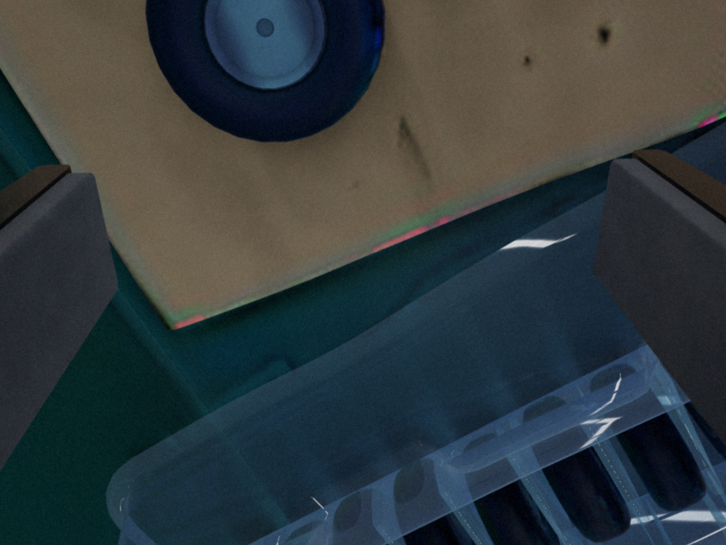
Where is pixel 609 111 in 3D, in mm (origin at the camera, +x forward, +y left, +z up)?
(166, -64, 42)

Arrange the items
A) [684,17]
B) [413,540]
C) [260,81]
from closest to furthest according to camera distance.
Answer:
[260,81], [684,17], [413,540]

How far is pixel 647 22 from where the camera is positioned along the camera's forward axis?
15.7 centimetres

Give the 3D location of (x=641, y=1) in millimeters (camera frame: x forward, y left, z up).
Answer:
(155, -68, 66)

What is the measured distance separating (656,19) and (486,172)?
55 millimetres

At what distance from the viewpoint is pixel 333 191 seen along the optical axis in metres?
0.174

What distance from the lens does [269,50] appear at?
11.7 cm

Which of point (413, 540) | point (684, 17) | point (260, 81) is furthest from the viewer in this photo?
point (413, 540)

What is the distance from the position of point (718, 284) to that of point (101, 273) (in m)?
0.073

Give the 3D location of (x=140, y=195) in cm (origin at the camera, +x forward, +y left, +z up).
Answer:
(17.3, 6.0, 2.1)

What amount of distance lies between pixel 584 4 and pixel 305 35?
7.8 cm

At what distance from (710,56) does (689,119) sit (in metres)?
0.016

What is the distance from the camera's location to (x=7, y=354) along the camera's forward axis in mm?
61

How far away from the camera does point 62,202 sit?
74 millimetres

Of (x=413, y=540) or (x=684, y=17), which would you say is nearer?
(x=684, y=17)

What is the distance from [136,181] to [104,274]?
92 millimetres

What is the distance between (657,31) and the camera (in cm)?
15.8

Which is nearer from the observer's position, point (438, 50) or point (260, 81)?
point (260, 81)

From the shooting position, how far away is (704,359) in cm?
6.4

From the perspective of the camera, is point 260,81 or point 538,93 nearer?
point 260,81

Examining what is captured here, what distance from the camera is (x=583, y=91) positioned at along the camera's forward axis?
0.164 meters

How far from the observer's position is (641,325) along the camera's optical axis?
0.078 m

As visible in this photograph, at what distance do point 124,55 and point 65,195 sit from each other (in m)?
0.096
